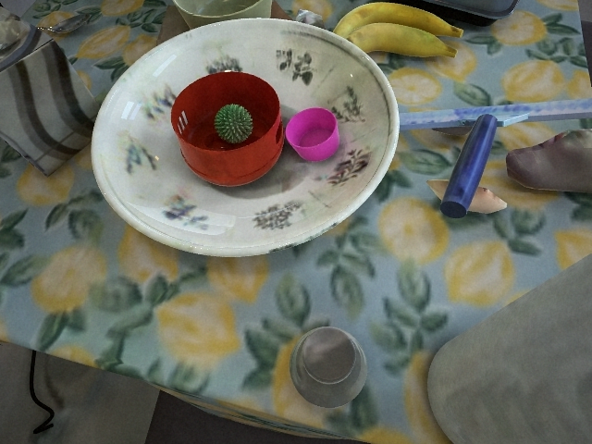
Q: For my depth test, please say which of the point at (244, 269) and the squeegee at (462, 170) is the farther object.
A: point at (244, 269)
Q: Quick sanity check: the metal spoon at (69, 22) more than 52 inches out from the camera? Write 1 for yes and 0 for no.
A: 0
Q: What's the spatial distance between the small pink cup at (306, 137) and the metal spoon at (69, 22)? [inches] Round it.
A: 19
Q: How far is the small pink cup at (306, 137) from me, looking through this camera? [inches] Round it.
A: 18
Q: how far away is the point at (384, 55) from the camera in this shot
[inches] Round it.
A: 21
